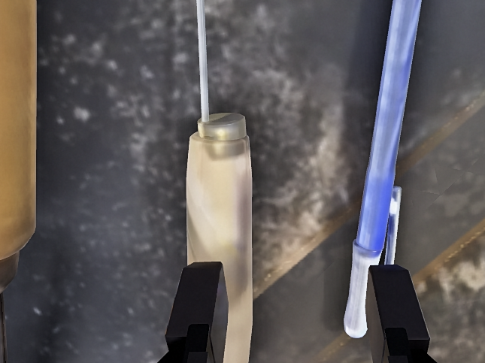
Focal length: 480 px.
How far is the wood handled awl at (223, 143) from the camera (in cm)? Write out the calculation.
Physical span ≈ 1.7 cm
Opposite edges: (189, 143), (249, 143)
Apparent span = 249 - 189 = 60 px
Depth = focal length * physical span / apparent span = 480 * 1.7 / 60 = 13.6 cm
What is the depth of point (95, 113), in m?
0.148
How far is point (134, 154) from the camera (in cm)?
15.2
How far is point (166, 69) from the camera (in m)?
0.144
